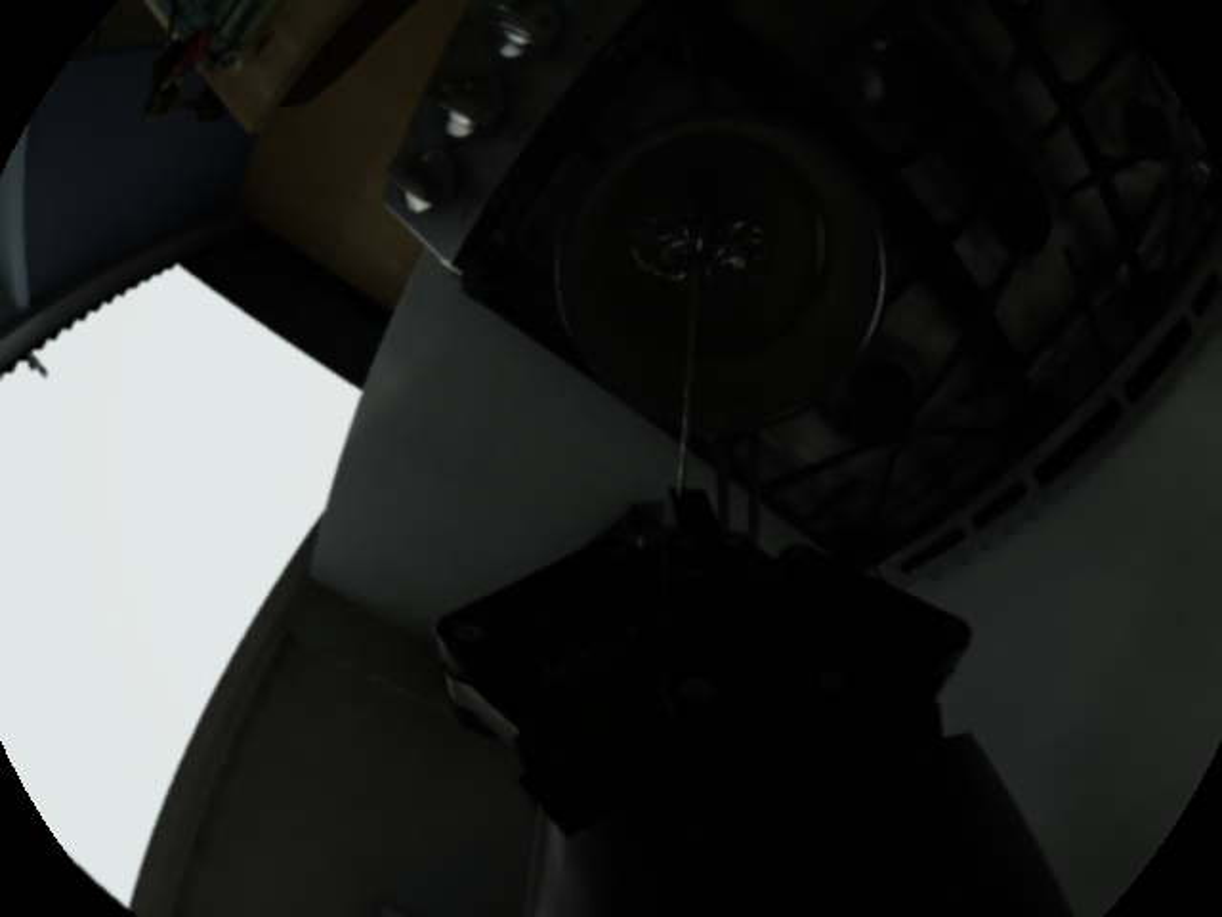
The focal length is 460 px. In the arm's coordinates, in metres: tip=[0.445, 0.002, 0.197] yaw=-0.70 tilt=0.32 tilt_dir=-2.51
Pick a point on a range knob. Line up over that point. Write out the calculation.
Range knob: at (424, 176)
Where the gripper would land: (676, 324)
Error right in the picture ≈ -0.193 m
Error up in the picture ≈ 0.104 m
Picture right, in the arm's axes = (cos(yaw), sin(yaw)) = (cos(-0.70), sin(-0.70)) = (0.765, -0.644)
Picture up, in the arm's axes = (-sin(yaw), cos(yaw)) = (0.644, 0.765)
Move = error right · picture right + error up · picture up = -0.193 · (0.765, -0.644) + 0.104 · (0.644, 0.765) = (-0.081, 0.204) m
New position = tip + move = (0.445, 0.002) + (-0.081, 0.204) = (0.364, 0.206) m
Distance to move = √((-0.081)² + 0.204²) = 0.219 m
Already lined up (within 0.02 m)? 0.219 ≥ 0.02, so no
